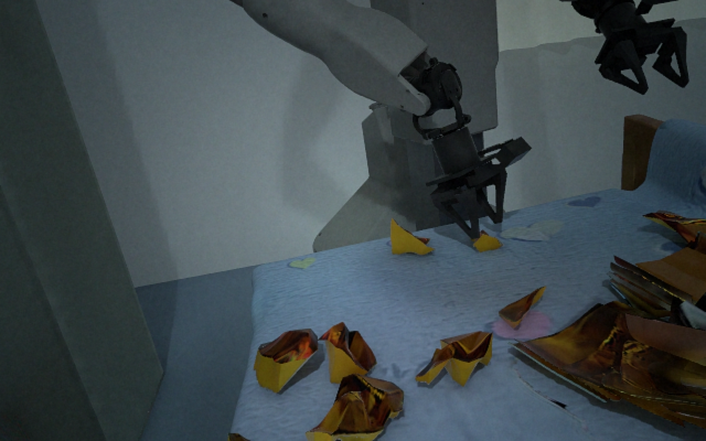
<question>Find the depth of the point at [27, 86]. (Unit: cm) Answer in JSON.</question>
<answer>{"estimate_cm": 106}</answer>
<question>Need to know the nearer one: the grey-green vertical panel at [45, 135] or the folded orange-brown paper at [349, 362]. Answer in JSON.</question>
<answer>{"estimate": "folded orange-brown paper"}</answer>
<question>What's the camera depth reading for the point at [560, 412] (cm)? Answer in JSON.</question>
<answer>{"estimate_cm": 47}</answer>
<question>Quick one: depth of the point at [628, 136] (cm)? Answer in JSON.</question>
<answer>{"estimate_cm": 109}</answer>
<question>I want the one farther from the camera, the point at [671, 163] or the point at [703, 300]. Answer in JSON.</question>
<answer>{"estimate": "point at [671, 163]"}</answer>
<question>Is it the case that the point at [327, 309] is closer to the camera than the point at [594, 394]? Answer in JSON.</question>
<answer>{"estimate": false}</answer>
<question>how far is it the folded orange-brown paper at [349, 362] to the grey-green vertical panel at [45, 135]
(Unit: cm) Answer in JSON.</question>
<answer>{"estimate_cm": 91}</answer>
